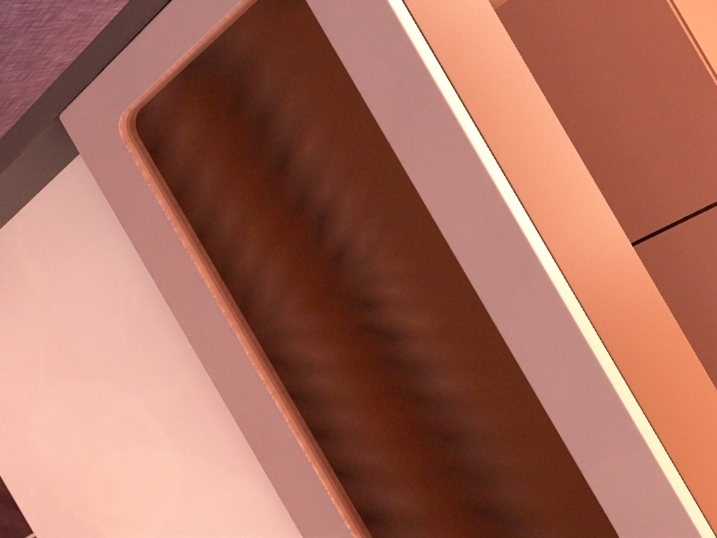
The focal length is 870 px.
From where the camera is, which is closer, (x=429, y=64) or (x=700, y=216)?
(x=429, y=64)

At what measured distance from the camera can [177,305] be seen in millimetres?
346

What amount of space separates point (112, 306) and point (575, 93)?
1.062 meters

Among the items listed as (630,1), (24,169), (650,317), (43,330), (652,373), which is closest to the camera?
(652,373)

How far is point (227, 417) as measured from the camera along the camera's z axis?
1.358 feet

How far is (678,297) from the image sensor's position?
1355mm

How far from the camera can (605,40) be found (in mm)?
1300

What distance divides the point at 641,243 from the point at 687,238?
0.071 metres

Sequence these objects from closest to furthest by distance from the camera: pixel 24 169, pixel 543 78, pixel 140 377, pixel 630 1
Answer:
pixel 24 169 < pixel 140 377 < pixel 630 1 < pixel 543 78

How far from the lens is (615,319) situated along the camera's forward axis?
28.6cm

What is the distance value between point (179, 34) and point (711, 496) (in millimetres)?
238

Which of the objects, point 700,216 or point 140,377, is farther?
point 700,216

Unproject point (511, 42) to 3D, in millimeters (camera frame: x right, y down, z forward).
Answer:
(58, -85, 327)

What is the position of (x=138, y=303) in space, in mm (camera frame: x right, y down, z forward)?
(-107, 17, 423)

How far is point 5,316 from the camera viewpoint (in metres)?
0.479

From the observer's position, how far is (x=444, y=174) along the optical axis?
0.271 m

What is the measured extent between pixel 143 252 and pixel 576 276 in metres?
0.171

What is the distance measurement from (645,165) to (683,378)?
1.084 meters

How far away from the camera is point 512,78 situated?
0.311m

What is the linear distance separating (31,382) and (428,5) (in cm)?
32.3

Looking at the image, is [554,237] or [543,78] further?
[543,78]

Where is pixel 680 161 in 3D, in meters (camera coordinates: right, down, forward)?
(0.482, -0.161, 1.295)

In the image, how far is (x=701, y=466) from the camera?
28.5 centimetres
